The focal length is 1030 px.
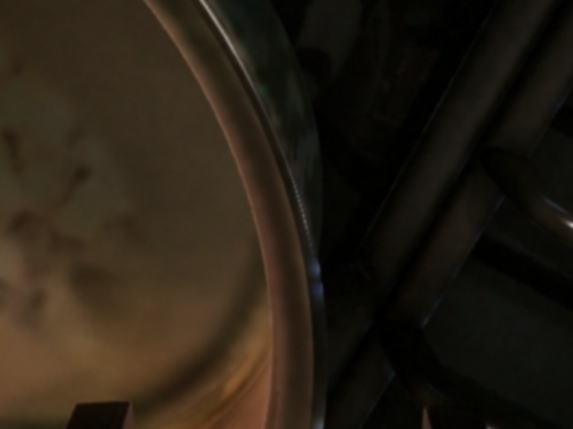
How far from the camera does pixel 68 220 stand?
24.8 centimetres

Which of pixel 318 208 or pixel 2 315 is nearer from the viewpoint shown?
pixel 318 208

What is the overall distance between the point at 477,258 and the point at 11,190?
142mm

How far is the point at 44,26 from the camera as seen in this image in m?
0.233

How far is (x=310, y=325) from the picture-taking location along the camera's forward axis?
149 mm

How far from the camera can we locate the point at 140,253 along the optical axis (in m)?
0.248

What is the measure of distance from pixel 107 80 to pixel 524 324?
0.508ft

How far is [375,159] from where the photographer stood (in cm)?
30.7

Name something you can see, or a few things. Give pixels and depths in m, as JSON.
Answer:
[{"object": "stove grate", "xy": [503, 142], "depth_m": 0.258}]

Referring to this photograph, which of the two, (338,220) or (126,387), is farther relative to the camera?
(338,220)

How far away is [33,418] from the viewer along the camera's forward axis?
268 mm

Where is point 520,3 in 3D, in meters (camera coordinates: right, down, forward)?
(0.056, -0.051, 0.246)

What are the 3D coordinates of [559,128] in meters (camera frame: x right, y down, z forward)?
(0.079, -0.025, 0.296)

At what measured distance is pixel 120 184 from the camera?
243 millimetres

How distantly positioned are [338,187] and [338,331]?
5.0 centimetres

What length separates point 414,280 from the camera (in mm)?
274

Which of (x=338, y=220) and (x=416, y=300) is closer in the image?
(x=416, y=300)

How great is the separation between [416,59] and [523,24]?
52 millimetres
